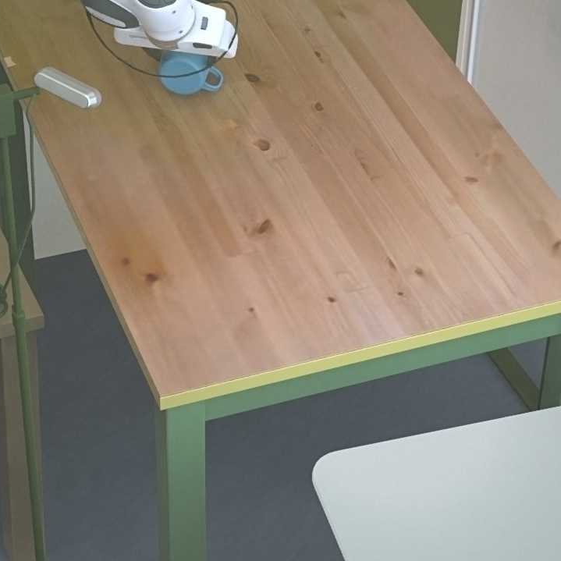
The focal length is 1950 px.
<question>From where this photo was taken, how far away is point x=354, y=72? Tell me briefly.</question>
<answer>Estimated at 3.38 m.</answer>
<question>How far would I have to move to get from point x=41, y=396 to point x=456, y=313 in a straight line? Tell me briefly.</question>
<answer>Roughly 1.19 m in a straight line.</answer>
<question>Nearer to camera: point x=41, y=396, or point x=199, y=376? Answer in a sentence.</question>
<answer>Point x=199, y=376 is closer.</answer>
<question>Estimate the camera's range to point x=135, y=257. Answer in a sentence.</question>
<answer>It's about 2.99 m away.</answer>
